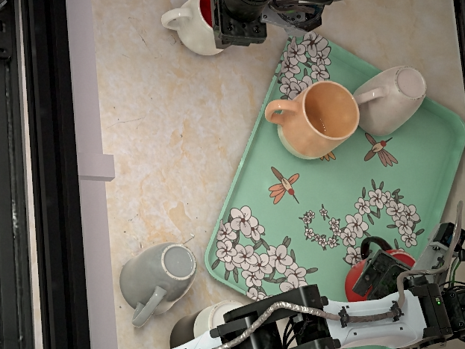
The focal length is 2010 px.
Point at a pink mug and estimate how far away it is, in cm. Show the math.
Location: (384, 99)
Endpoints: (373, 77), (406, 121)
Apparent size = sqrt((406 - 373)^2 + (121 - 77)^2) = 55 px
Physical size: about 7.8 cm
Depth = focal length * physical size / apparent size = 2010 * 7.8 / 55 = 285.1 cm
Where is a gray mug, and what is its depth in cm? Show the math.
Location: (139, 282)
Endpoints: (140, 253), (172, 304)
Apparent size = sqrt((172 - 140)^2 + (304 - 253)^2) = 60 px
Physical size: about 8.0 cm
Depth = focal length * physical size / apparent size = 2010 * 8.0 / 60 = 268.0 cm
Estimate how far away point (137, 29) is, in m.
2.81
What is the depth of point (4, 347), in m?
2.58
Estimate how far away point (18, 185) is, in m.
2.66
